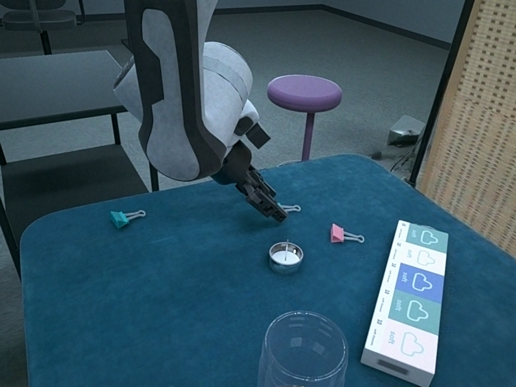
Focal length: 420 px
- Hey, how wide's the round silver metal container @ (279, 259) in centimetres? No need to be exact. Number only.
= 5
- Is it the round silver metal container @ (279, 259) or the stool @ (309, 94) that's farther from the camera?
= stool
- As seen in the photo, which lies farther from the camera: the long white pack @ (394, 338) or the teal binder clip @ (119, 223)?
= teal binder clip
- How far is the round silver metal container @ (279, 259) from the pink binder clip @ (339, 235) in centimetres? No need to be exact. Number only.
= 12
